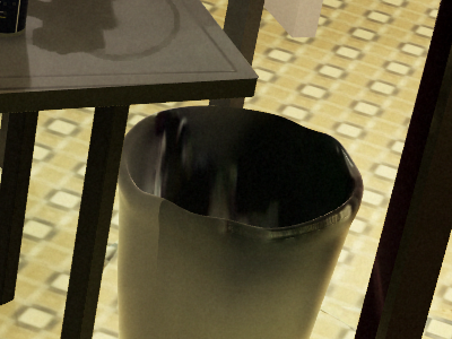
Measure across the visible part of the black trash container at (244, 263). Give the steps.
Actual size ~ 33.1 cm
Edges: (117, 244), (329, 280)
Apparent size = sqrt((329 - 117)**2 + (280 - 244)**2) = 215 px
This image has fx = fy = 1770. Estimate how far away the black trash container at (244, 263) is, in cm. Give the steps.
Distance from the camera = focal length * actual size / apparent size = 1770 * 33.1 / 215 = 272.5 cm
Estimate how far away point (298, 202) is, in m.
2.907
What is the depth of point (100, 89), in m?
2.331
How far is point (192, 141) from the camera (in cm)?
288.6
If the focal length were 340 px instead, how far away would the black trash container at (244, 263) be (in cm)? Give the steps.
Distance from the camera = focal length * actual size / apparent size = 340 * 33.1 / 215 = 52.3 cm
